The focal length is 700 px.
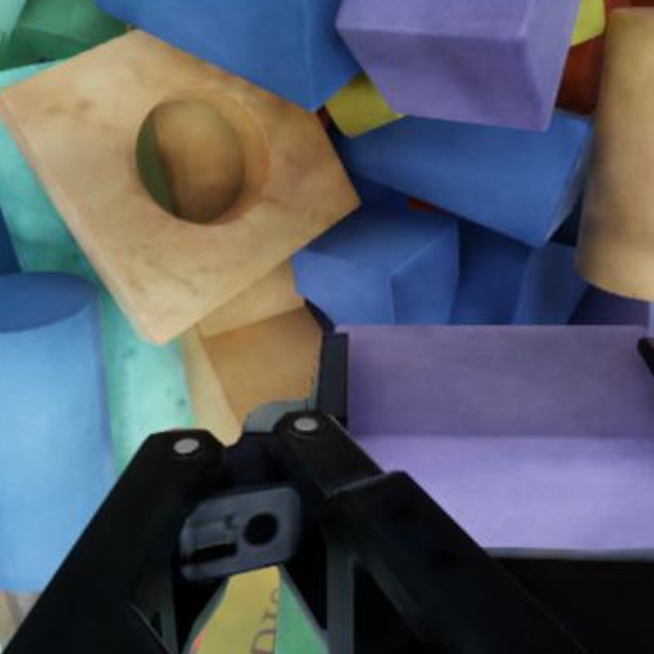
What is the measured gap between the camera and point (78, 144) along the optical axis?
168 millimetres

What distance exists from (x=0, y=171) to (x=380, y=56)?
113 millimetres

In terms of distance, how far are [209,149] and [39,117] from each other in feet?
0.171

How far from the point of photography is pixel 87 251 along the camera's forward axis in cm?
18.3

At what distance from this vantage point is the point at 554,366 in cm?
15.5

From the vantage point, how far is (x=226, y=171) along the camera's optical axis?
20.6cm

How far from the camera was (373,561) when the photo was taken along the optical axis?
3.51 inches

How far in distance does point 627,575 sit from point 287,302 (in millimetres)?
142

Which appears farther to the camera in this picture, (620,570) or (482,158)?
(482,158)

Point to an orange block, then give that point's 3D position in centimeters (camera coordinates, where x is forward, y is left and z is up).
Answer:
(143, 271), at (17.9, 4.7, 1.5)

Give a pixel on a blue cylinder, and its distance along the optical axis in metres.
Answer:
(17, 415), 0.174 metres

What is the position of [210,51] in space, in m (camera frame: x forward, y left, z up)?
(0.159, 0.028, 0.066)

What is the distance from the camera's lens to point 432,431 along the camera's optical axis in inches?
5.52

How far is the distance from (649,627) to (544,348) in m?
0.082

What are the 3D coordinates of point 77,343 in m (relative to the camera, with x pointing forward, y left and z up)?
(0.176, 0.061, -0.003)

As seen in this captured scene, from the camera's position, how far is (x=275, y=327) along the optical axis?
214 mm

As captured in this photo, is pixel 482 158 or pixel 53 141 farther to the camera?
pixel 482 158

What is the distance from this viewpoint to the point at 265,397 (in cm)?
19.5

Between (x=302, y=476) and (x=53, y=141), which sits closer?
(x=302, y=476)
